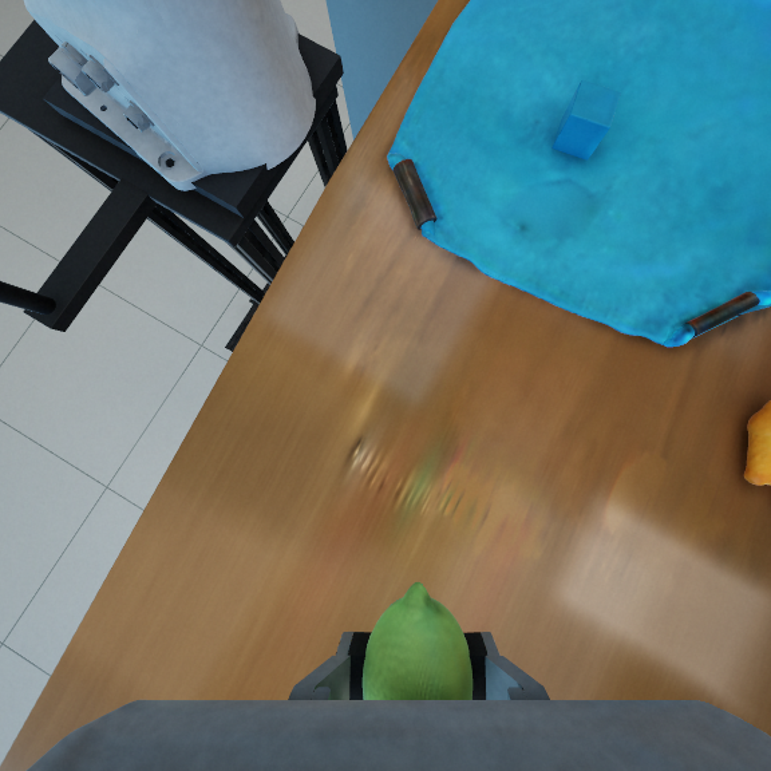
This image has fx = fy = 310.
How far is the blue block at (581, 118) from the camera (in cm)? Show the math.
Real size ≈ 3.2 cm
Edges: (565, 113), (610, 128)
Size in pixels = √((610 − 565)² + (128 − 113)²) = 47 px
Distance = focal length × real size / size in pixels = 310 × 3.2 / 47 = 21.1 cm
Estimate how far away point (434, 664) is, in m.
0.115
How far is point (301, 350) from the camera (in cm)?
22.1
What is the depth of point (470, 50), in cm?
24.5
